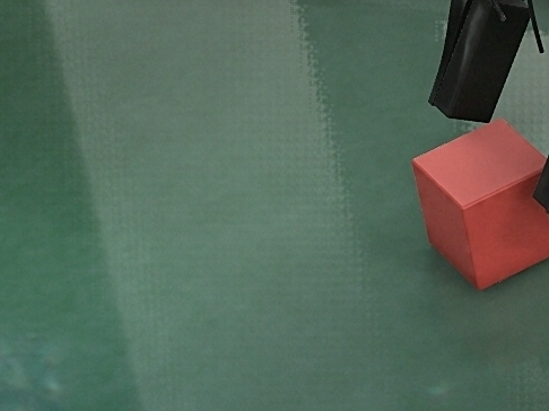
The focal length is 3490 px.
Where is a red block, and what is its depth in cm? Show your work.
Position in the image: (473, 237)
Endpoints: (458, 137), (521, 270)
Size in pixels = sqrt((521 - 458)^2 + (270 - 137)^2) = 147 px
True size: about 4.9 cm
Distance = focal length * true size / size in pixels = 3490 * 4.9 / 147 = 116.3 cm
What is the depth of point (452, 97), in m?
1.167
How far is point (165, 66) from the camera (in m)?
1.294
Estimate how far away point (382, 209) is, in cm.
119.8
